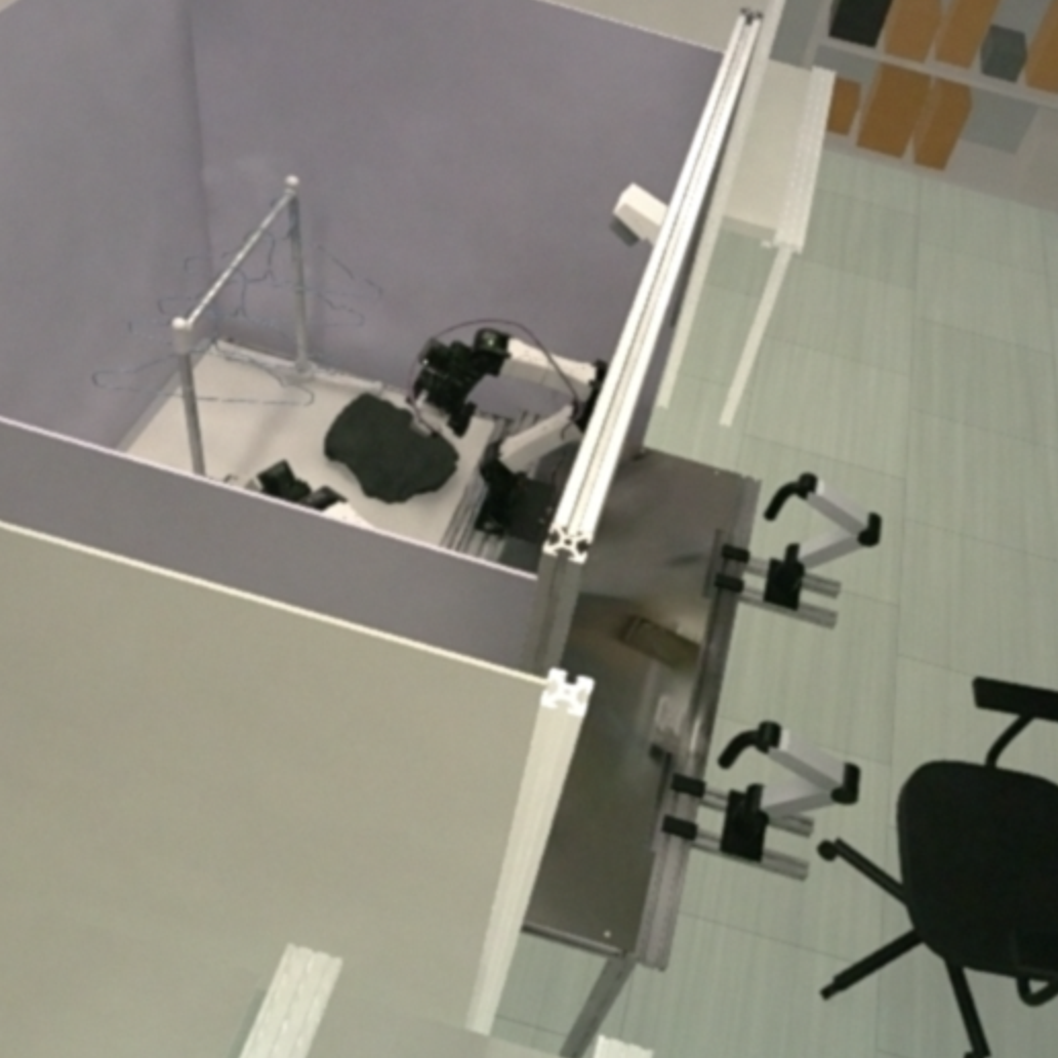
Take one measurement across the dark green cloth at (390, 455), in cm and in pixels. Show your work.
Physical span: about 28.3 cm
Opposite edges: (337, 414), (436, 491)
Span in pixels = sqrt((436 - 337)^2 + (491 - 414)^2) = 125 px
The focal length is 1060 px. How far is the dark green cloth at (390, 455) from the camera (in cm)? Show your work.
Depth = focal length * physical span / span in pixels = 1060 * 28.3 / 125 = 240.0 cm
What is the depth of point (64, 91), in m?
1.752
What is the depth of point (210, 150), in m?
2.256
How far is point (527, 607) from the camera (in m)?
1.105
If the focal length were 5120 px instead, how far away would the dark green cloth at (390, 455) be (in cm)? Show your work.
Depth = focal length * physical span / span in pixels = 5120 * 28.3 / 125 = 1159.2 cm
